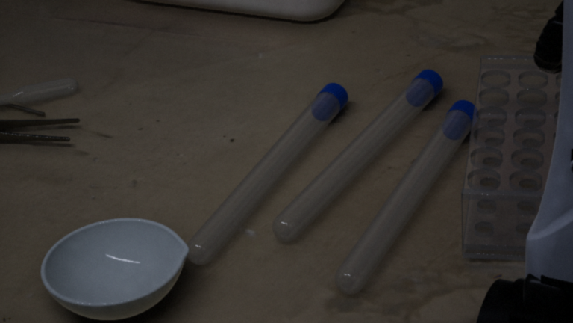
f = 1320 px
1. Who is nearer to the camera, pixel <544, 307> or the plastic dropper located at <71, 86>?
pixel <544, 307>
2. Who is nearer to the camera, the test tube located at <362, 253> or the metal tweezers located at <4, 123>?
test tube
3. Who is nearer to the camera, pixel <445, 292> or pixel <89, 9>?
pixel <445, 292>
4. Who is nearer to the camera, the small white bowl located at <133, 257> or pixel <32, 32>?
small white bowl located at <133, 257>
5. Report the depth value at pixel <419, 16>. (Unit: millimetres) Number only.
829
